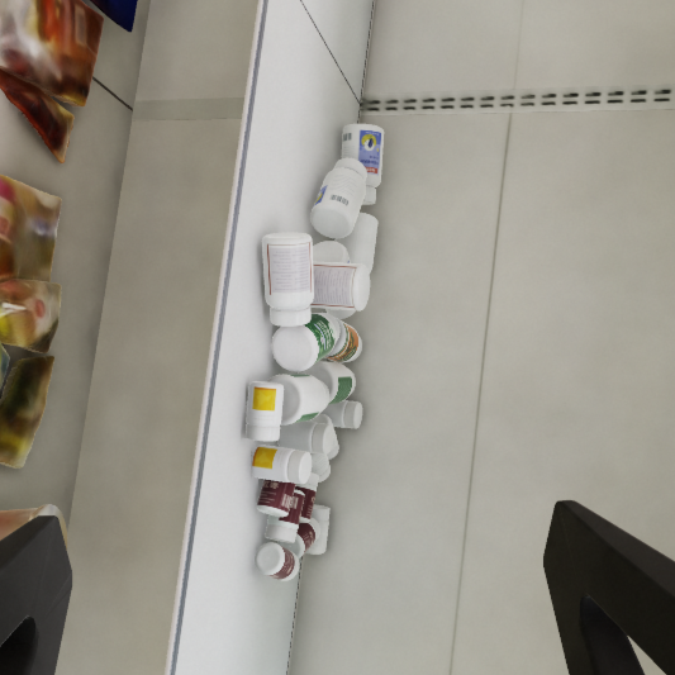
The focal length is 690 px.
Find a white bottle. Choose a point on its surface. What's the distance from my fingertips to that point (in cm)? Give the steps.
Where the fingertips would meet: pixel (312, 538), depth ≈ 11.0 cm
White bottle: pixel (283, 277), depth ≈ 63.9 cm
Ahead = object depth - fingertip depth = 63.9 - 11.0 = 52.9 cm
Right of the fingertips ≈ -5.6 cm
Down from the fingertips ≈ -11.7 cm
Distance = √(ahead² + right² + down²) = √(52.9² + (-5.6)² + (-11.7)²) = 54.5 cm
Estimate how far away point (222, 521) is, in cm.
63.1
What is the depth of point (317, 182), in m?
0.77
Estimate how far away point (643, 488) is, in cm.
73.8
